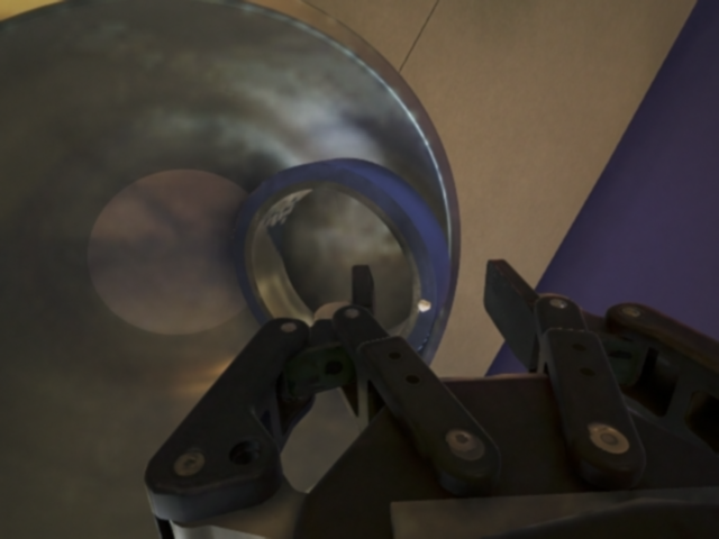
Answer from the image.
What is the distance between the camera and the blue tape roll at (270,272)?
7.9 inches
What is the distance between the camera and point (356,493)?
2.8 inches
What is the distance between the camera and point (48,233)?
6.3 inches
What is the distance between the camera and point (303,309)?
8.4 inches
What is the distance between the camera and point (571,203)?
13.8 inches
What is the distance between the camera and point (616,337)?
4.7 inches
